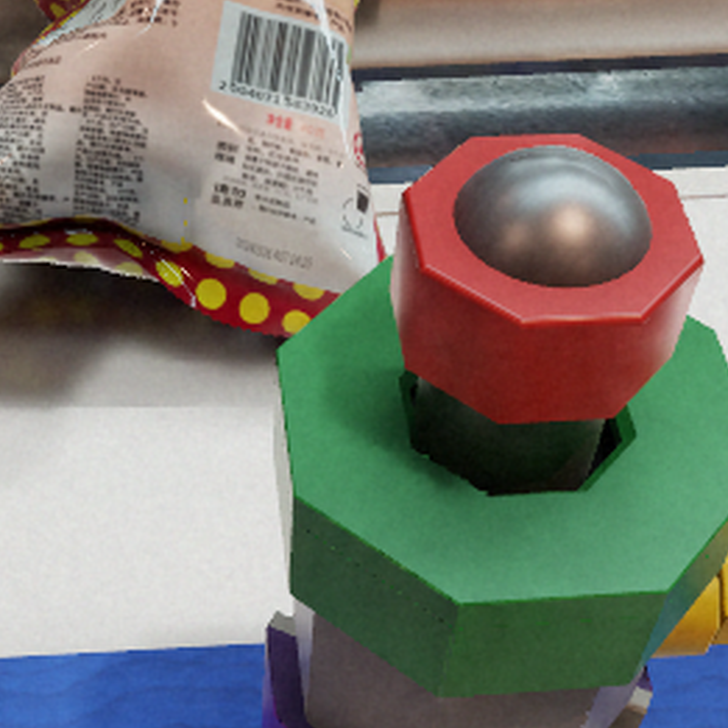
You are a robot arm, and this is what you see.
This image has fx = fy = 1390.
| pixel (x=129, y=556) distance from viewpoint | 13.9 inches. |
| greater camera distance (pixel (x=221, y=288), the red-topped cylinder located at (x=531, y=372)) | Pixel (x=221, y=288). |
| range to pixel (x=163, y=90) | 14.4 inches. |
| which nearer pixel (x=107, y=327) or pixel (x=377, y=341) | Pixel (x=377, y=341). |
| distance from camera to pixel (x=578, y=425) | 6.8 inches. |
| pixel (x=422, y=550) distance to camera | 6.6 inches. |
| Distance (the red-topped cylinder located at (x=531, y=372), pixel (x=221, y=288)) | 9.2 inches. |
